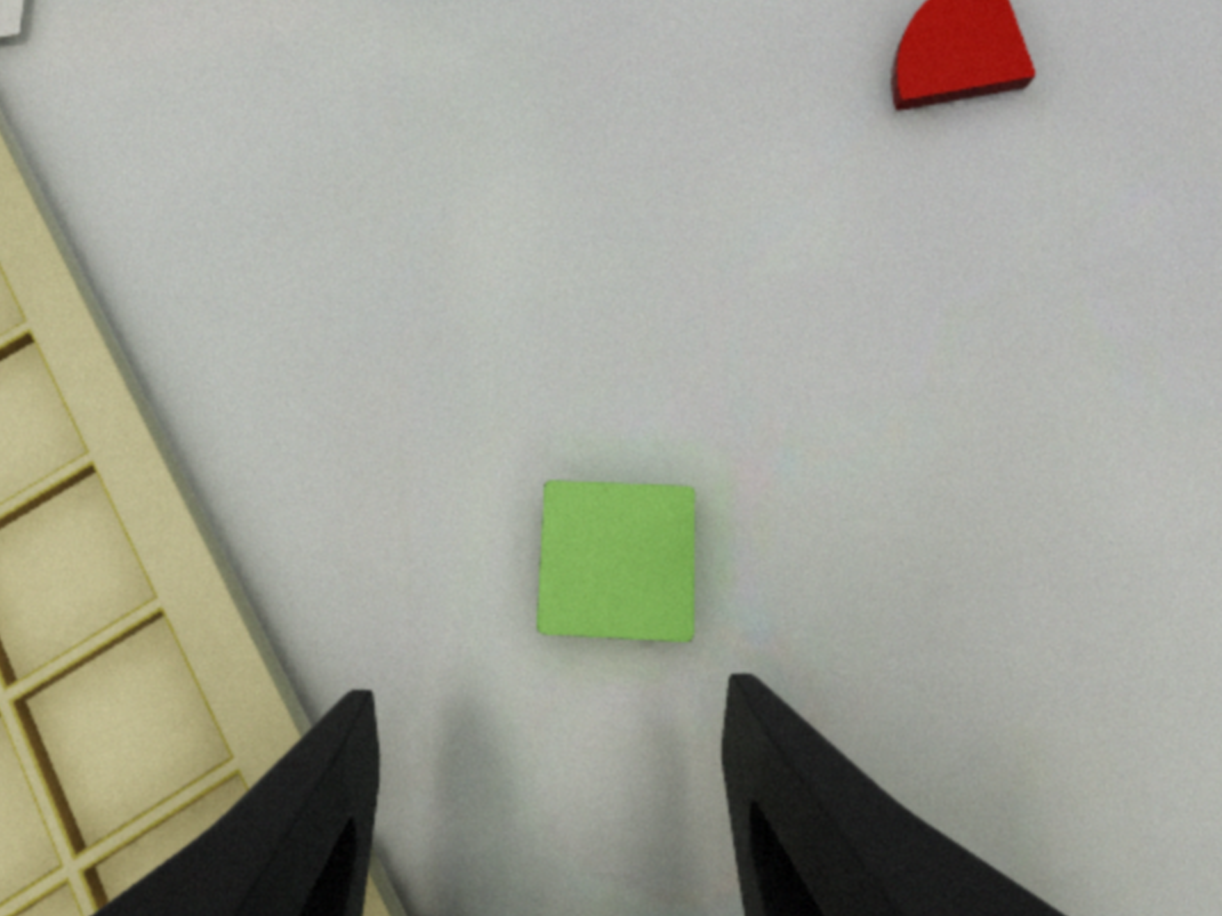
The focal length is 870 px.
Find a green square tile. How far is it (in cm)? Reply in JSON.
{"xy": [631, 565], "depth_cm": 14.1}
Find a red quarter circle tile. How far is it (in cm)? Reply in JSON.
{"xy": [949, 37], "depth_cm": 16.2}
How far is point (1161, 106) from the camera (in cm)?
16.1
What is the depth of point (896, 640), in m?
0.14
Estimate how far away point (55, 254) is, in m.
0.16
